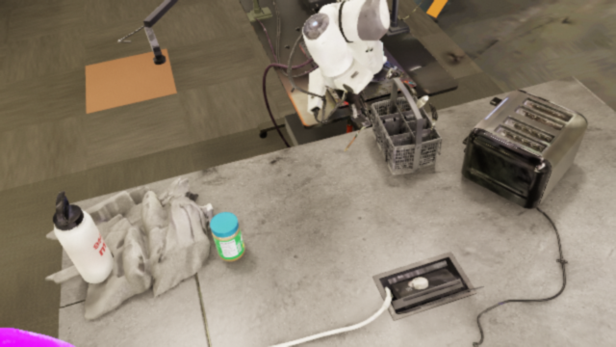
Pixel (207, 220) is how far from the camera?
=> 1.48 m
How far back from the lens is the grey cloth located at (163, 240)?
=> 1.40 m
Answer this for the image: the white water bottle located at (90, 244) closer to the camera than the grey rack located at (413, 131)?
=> yes
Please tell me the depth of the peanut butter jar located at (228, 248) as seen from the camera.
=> 1.40 m
